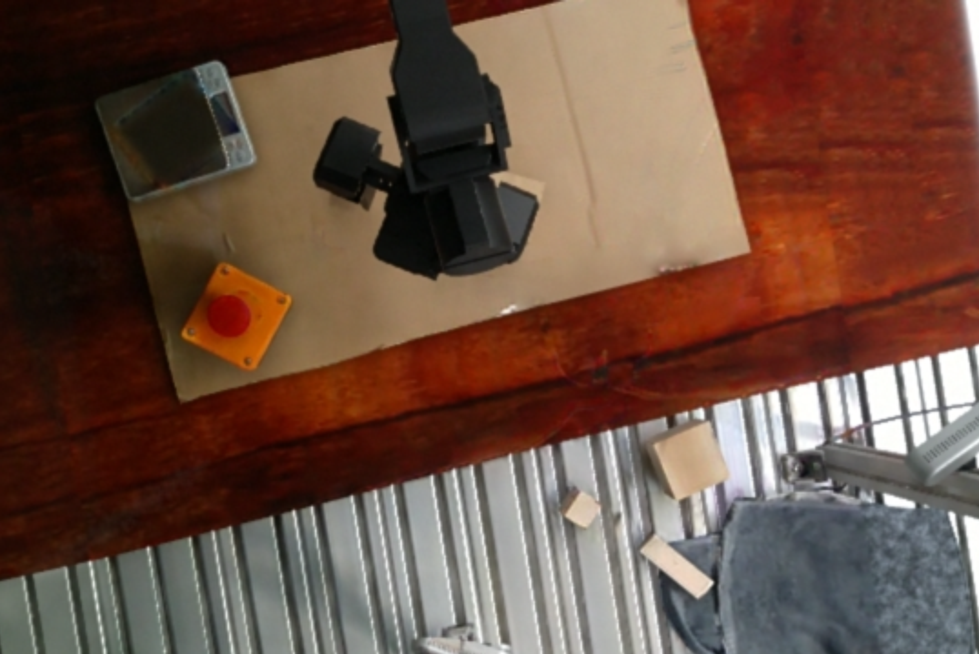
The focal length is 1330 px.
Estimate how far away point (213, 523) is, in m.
1.29
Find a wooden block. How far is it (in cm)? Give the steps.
Position in the image: (674, 560)
Edge pixels: (644, 540), (705, 590)
Span in the image = sqrt((705 - 644)**2 + (590 - 540)**2) = 79 px
Actual span ~ 8.0 cm
Depth = focal length * actual span / span in the image = 1330 * 8.0 / 79 = 134.7 cm
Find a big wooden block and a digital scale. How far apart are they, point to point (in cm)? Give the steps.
Big wooden block: at (696, 469), depth ~ 128.7 cm
Digital scale: at (142, 122), depth ~ 126.4 cm
Gap across the image ~ 62.1 cm
Depth gap = 128.7 - 126.4 = 2.3 cm
Straight-line distance = sqrt(gap across the image**2 + depth gap**2) = sqrt(62.1**2 + 2.3**2) = 62.1 cm
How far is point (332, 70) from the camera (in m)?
1.31
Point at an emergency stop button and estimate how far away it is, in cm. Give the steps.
Position in the image: (228, 316)
Edge pixels: (218, 355), (258, 278)
Span in the image = sqrt((258 - 218)**2 + (355 - 278)**2) = 87 px
Actual span ~ 7.9 cm
Depth = focal length * actual span / span in the image = 1330 * 7.9 / 87 = 120.8 cm
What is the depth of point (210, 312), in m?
1.19
